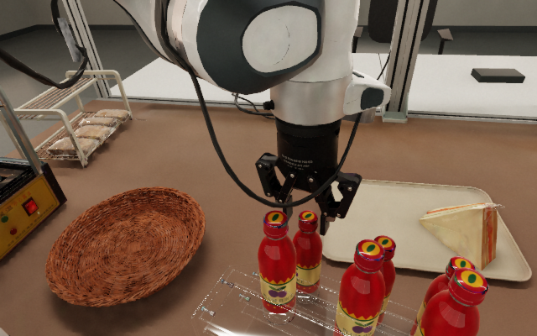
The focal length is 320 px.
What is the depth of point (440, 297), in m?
0.32
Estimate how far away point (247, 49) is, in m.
0.23
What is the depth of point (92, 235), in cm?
69.7
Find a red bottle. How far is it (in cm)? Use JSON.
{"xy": [276, 266], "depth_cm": 37.7}
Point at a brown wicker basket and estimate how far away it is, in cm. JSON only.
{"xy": [81, 291], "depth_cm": 57.4}
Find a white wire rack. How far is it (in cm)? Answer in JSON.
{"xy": [71, 136], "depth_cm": 87.5}
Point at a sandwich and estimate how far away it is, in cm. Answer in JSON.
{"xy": [457, 223], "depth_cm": 61.2}
